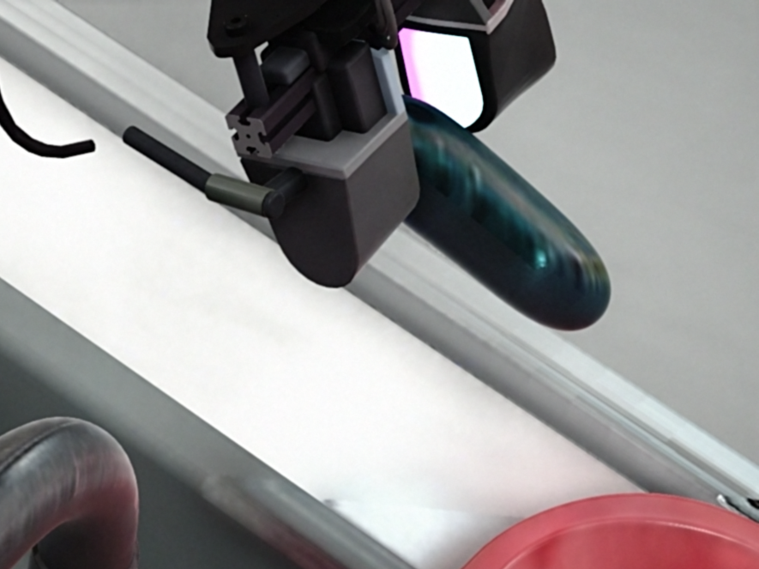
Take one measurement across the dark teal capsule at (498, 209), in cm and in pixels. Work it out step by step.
Actual size ≈ 2.5 cm
Edge pixels: (456, 265), (523, 177)
Size in the image = √((523 - 456)² + (265 - 177)²) = 111 px
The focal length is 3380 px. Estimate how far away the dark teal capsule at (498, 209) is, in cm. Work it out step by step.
Distance = focal length × actual size / size in the image = 3380 × 2.5 / 111 = 76.1 cm
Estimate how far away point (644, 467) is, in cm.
82.9
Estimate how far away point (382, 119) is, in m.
0.726
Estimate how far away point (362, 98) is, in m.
0.720
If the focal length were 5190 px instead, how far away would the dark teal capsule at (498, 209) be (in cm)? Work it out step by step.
Distance = focal length × actual size / size in the image = 5190 × 2.5 / 111 = 116.9 cm
